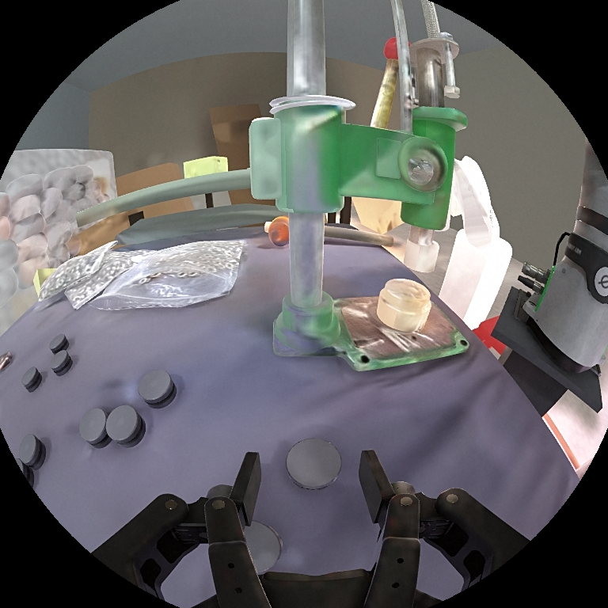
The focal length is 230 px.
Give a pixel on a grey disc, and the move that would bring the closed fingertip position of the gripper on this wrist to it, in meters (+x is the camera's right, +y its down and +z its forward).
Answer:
(89, 423), offset (-0.181, 0.011, 0.003)

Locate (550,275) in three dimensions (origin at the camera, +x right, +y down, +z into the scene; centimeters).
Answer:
(34.3, -3.9, 17.7)

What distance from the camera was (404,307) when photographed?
206 millimetres

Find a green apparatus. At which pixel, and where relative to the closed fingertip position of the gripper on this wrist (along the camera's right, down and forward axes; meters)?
(290, 144), offset (-0.012, -0.193, 0.019)

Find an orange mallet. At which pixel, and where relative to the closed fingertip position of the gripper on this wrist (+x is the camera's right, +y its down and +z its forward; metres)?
(374,237), offset (0.159, -0.241, 0.382)

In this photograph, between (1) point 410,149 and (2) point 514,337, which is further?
(2) point 514,337

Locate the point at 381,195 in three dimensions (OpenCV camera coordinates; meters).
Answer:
(0.057, -0.080, 0.147)

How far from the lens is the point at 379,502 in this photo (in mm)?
64

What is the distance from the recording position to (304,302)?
0.639 feet

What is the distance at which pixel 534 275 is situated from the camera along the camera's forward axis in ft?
0.779

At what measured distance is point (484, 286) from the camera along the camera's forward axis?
25.19 inches

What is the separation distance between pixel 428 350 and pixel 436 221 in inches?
4.74

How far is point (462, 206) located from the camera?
409 millimetres

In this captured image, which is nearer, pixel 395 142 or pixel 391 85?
pixel 395 142

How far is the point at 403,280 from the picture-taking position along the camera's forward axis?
237 millimetres

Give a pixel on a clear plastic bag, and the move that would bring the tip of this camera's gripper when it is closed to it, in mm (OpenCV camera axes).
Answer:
[70, 271], offset (-535, -163, 208)

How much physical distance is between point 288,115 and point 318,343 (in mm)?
185

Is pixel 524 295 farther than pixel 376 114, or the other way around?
pixel 524 295

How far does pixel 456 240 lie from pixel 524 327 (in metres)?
0.597

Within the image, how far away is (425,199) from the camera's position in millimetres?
147

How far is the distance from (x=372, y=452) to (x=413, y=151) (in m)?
0.191
